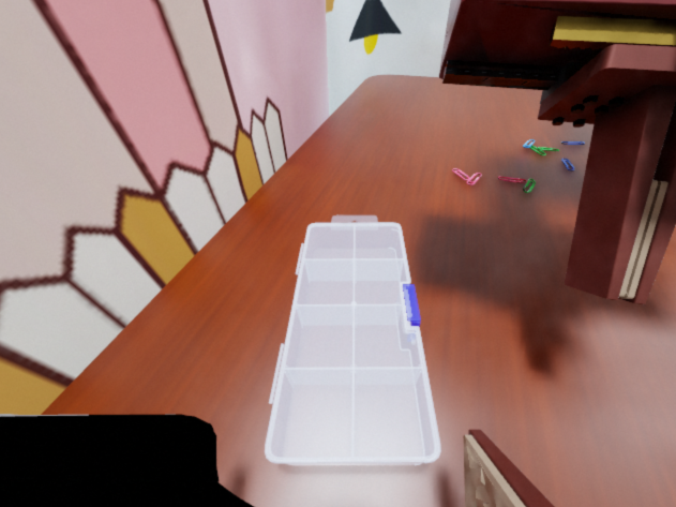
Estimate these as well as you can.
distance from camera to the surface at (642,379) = 0.122 m
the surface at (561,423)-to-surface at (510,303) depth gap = 0.047 m
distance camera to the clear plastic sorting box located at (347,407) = 0.104 m
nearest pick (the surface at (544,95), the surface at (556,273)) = the surface at (544,95)
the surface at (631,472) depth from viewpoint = 0.098 m
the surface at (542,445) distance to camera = 0.107 m
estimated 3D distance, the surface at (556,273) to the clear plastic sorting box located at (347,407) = 0.171 m
